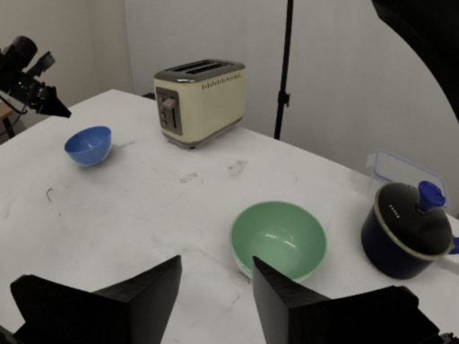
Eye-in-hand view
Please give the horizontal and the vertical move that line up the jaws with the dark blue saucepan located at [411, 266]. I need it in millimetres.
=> Right: 269 mm, then down: 100 mm
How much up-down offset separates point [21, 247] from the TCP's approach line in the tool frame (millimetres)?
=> Down: 118 mm
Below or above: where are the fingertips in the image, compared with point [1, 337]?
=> Above
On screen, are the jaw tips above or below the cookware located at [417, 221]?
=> Below
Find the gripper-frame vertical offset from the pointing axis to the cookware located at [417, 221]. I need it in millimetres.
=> Down: 38 mm
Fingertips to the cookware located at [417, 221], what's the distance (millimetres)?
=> 310 mm
